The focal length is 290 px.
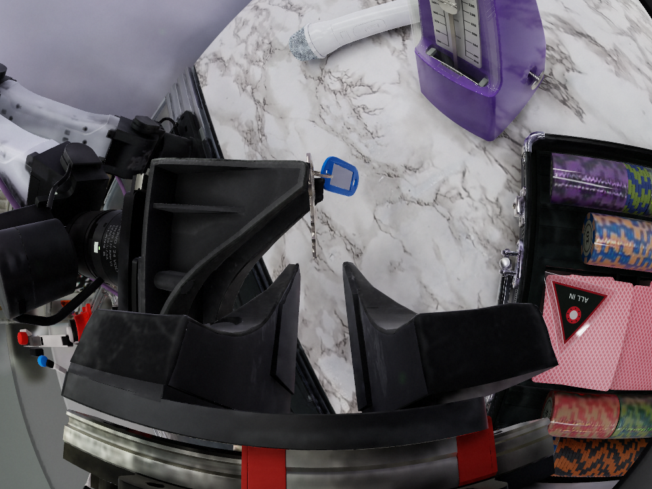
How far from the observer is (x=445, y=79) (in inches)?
7.26

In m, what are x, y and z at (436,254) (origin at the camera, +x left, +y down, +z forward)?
(-0.100, 0.009, 0.246)

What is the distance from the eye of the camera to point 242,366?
0.190 feet

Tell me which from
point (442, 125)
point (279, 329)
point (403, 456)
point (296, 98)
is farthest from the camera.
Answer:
point (296, 98)

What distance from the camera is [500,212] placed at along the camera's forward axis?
0.22 meters

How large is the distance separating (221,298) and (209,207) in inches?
2.74

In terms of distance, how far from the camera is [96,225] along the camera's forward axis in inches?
6.24

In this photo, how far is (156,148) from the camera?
1.192ft

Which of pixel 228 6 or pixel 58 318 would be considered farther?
pixel 228 6

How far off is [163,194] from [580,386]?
0.32m

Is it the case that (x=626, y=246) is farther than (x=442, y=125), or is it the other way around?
(x=442, y=125)

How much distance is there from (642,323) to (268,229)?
296 millimetres

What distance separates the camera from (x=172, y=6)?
0.37 metres

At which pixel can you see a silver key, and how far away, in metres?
(313, 221), 0.139 metres

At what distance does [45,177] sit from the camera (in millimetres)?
154

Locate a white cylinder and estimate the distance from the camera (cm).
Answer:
(333, 31), 26.7 cm

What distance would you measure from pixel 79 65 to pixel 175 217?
588mm

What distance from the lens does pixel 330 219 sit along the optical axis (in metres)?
0.30

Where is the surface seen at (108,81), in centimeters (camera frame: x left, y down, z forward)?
(47.2, -35.2, 42.6)

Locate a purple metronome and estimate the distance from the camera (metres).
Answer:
(513, 89), 0.167 metres
